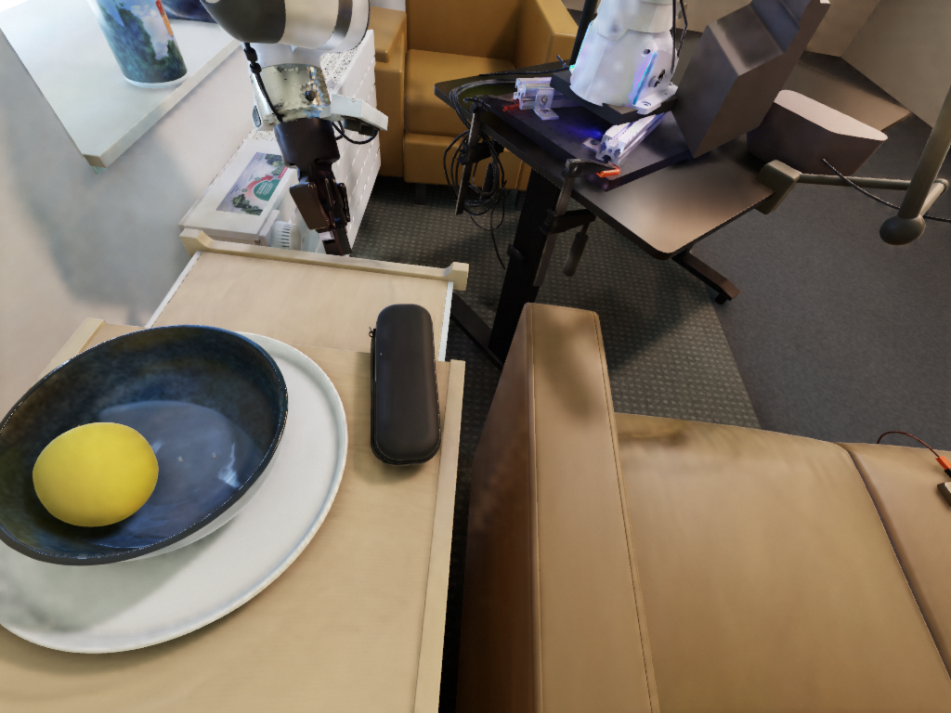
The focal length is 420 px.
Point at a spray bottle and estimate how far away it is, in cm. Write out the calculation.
Pixel: (140, 32)
Edge pixels: (112, 52), (169, 24)
Size in pixels = √((169 − 112)² + (52 − 24)²) = 64 px
Real size ≈ 8.9 cm
Depth = focal length × real size ÷ size in pixels = 420 × 8.9 ÷ 64 = 58.4 cm
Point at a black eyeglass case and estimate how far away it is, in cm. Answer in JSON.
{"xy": [403, 442], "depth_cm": 35.9}
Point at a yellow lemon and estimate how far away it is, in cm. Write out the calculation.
Pixel: (110, 462)
Edge pixels: (73, 429), (119, 521)
Size in pixels = √((119 − 73)² + (521 − 429)²) = 103 px
Real size ≈ 7.2 cm
Depth = focal length × real size ÷ size in pixels = 420 × 7.2 ÷ 103 = 29.4 cm
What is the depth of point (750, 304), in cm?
172.7
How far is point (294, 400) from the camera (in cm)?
39.9
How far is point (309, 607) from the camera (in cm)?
31.0
